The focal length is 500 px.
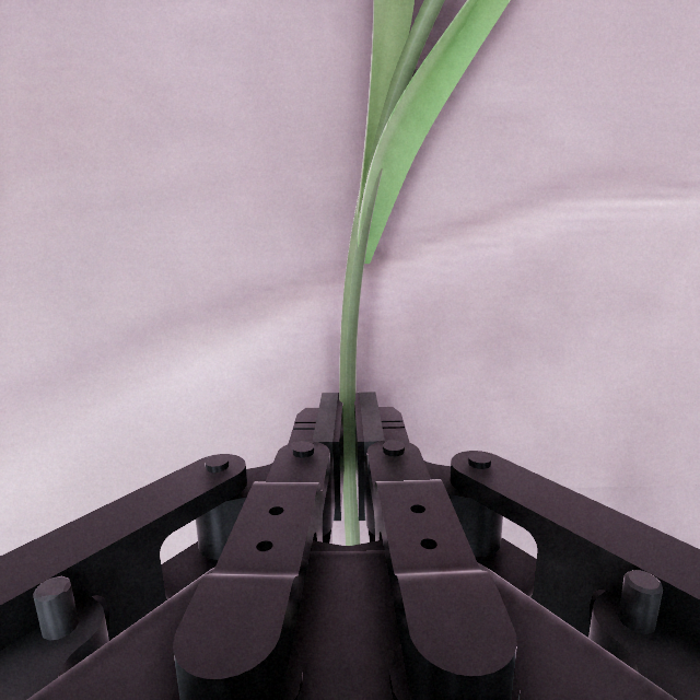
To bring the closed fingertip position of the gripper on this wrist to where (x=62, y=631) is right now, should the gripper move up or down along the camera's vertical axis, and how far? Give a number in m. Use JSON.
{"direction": "down", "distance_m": 0.017}

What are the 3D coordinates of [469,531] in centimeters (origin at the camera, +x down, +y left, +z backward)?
(3.8, -2.5, -10.6)

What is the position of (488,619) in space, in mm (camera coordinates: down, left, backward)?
(31, -16, -58)

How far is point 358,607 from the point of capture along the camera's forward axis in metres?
0.071

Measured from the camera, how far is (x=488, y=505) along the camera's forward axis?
3.93 inches

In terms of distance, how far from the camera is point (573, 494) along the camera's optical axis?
0.096 meters

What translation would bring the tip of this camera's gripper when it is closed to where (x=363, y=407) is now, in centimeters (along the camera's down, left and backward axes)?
(-0.8, -0.4, 1.1)

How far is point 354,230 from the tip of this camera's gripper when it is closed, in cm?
5.9

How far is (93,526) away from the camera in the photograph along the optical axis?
8.9cm

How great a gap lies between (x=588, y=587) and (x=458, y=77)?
0.124 m

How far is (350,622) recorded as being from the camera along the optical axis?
0.069m

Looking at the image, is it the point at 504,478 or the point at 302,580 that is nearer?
the point at 302,580

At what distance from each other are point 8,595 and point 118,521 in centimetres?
2.0

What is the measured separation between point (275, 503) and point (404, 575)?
1.12 inches

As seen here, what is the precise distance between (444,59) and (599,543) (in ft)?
0.395

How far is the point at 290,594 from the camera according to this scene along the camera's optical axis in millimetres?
63

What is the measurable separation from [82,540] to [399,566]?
5.4 centimetres

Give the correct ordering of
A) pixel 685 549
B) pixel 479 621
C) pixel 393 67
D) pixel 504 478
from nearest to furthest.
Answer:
pixel 479 621 < pixel 685 549 < pixel 504 478 < pixel 393 67

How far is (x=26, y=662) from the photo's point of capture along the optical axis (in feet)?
0.233

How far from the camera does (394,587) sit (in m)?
0.069

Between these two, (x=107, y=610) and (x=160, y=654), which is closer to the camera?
(x=160, y=654)

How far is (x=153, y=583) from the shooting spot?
9.2 cm

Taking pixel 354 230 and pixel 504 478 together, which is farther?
pixel 354 230

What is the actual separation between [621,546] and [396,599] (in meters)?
0.040

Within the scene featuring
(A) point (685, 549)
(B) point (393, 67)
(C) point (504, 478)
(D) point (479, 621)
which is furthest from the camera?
(B) point (393, 67)

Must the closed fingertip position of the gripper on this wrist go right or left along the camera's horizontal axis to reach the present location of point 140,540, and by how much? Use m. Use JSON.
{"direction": "left", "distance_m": 0.037}

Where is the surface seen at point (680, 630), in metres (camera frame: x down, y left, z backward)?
(0.041, -0.048, -0.073)
